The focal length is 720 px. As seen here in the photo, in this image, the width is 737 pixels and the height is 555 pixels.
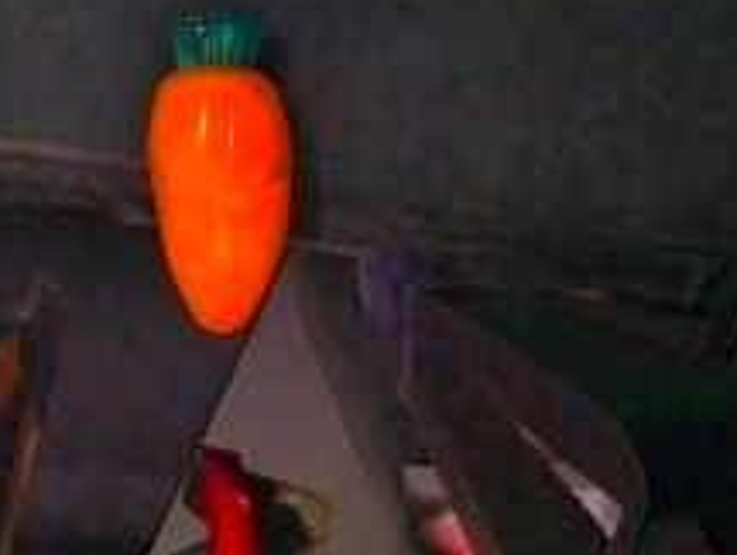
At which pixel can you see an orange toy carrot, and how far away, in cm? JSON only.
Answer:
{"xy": [231, 258], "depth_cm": 17.9}

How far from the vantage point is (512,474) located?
123 mm

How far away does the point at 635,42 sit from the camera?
0.224 m

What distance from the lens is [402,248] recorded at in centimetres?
23.4

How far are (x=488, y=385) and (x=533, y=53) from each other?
0.450 feet

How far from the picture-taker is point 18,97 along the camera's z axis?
17.7 cm

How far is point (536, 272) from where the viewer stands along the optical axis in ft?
0.825

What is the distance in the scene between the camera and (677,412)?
0.085m

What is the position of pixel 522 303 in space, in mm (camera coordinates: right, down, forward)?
(21, 3, 118)

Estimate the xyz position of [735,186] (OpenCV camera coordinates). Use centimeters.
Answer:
(10.7, -3.1, 25.5)

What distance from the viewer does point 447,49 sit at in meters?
0.208

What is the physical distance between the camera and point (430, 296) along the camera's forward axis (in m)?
0.123
